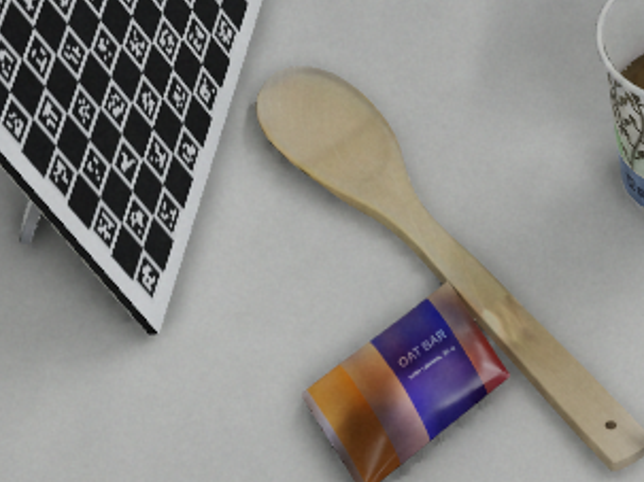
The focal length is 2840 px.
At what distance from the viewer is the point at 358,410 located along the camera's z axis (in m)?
1.366

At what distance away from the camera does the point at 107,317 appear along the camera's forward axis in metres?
1.431

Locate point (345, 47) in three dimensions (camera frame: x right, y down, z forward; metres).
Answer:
(0.013, -0.104, 1.530)

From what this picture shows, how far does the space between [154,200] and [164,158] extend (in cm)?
2.6

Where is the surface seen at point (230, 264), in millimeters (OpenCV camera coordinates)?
(-47, 12, 1447)

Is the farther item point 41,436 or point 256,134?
point 256,134

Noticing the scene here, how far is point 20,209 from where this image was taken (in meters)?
1.477

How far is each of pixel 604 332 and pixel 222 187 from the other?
0.216m

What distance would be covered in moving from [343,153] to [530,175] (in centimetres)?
9.7

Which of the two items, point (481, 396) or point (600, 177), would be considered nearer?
point (481, 396)

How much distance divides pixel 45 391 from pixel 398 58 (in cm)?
27.4

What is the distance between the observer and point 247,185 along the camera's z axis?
4.845 ft

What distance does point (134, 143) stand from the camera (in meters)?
1.424

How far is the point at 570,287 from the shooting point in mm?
1424

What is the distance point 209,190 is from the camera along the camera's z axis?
1.477 m

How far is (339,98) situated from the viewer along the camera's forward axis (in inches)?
59.05
